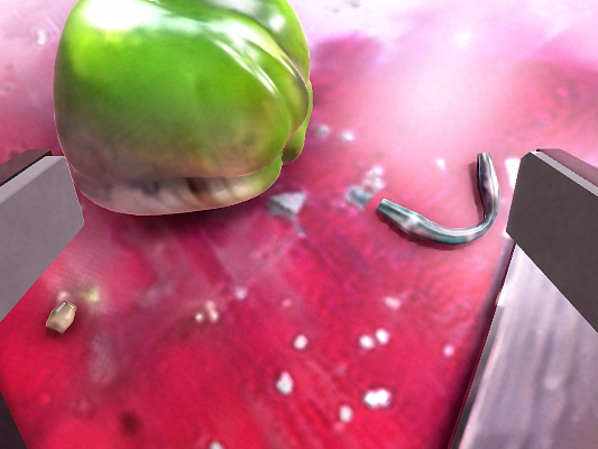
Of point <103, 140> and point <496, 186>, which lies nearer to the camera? point <103, 140>
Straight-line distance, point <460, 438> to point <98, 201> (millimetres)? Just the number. 151
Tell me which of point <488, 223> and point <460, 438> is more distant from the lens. point <488, 223>
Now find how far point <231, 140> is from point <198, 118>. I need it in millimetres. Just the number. 13
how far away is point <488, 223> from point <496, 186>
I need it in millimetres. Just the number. 17
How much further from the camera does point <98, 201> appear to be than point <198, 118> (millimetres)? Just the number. 22
